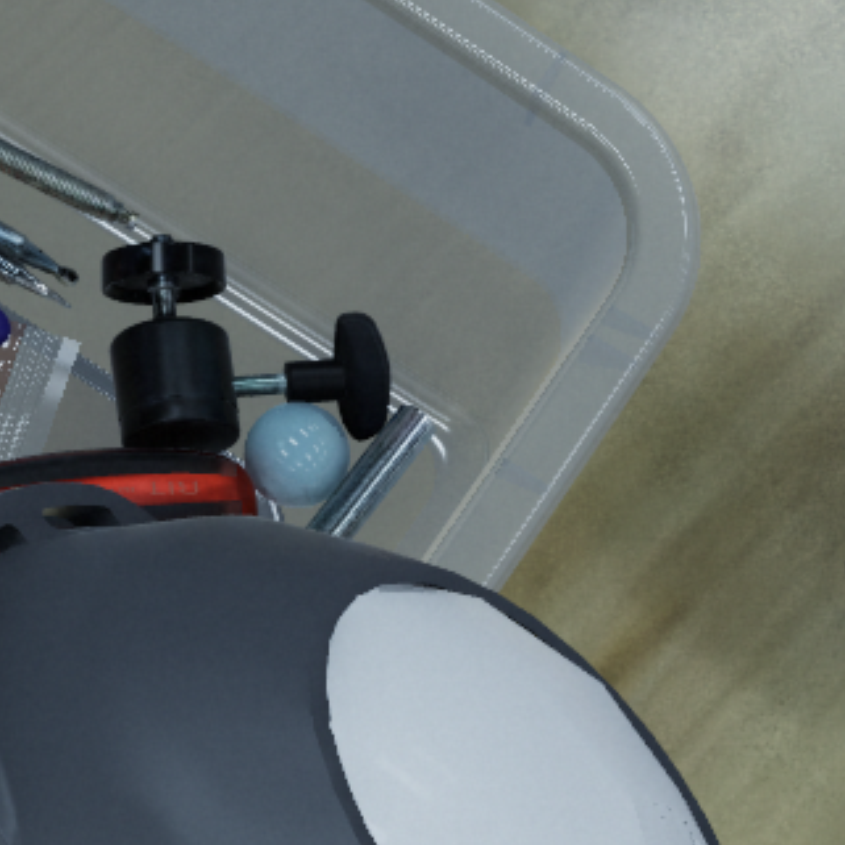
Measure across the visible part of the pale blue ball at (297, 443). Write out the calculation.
Real size ≈ 2.4 cm
Endpoints: (297, 402), (297, 507)
Apparent size = 507 − 402 = 105 px
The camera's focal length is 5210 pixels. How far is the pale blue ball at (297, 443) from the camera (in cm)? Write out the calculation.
Depth = focal length × real size / apparent size = 5210 × 2.4 / 105 = 119.1 cm
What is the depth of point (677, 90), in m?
1.27
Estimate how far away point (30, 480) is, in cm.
119.1
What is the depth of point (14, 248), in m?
1.24
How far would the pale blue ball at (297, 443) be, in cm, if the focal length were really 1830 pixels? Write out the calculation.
Depth = focal length × real size / apparent size = 1830 × 2.4 / 105 = 41.8 cm
